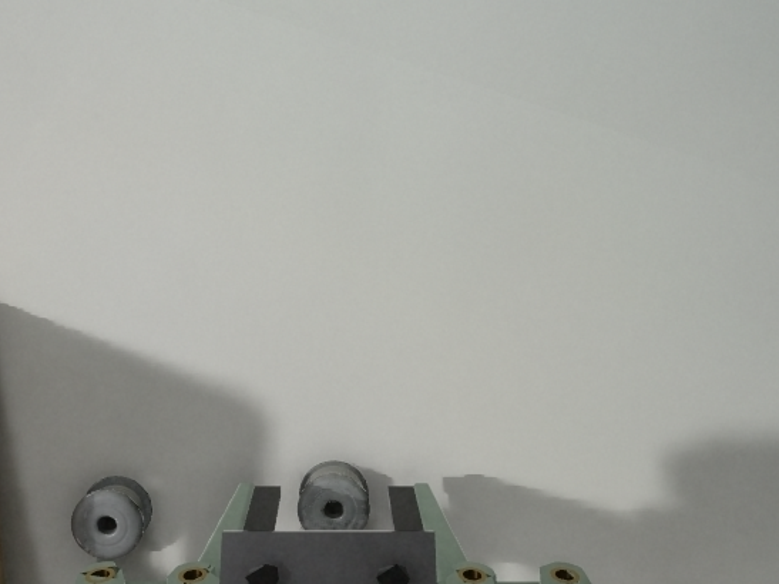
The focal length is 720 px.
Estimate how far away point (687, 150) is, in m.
0.219
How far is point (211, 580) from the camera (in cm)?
15.0
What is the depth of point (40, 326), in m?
0.224
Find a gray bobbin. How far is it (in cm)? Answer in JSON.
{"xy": [343, 517], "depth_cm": 21.7}
